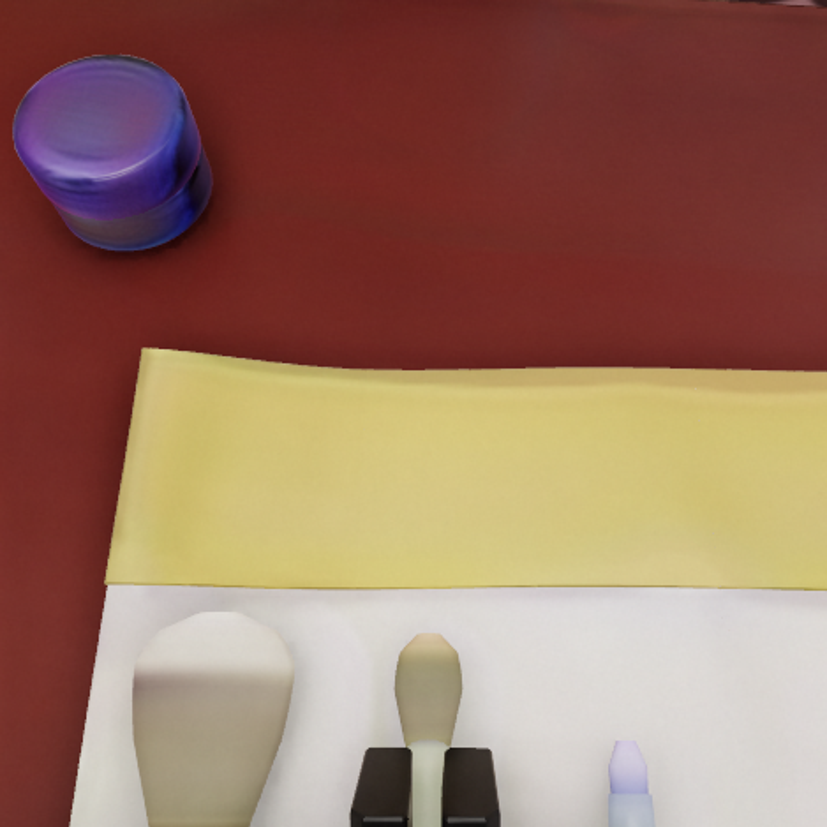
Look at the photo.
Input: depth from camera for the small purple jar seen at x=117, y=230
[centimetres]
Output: About 17.4 centimetres
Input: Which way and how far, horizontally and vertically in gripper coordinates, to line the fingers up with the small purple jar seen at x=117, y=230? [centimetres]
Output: Left by 6.6 centimetres / up by 9.5 centimetres
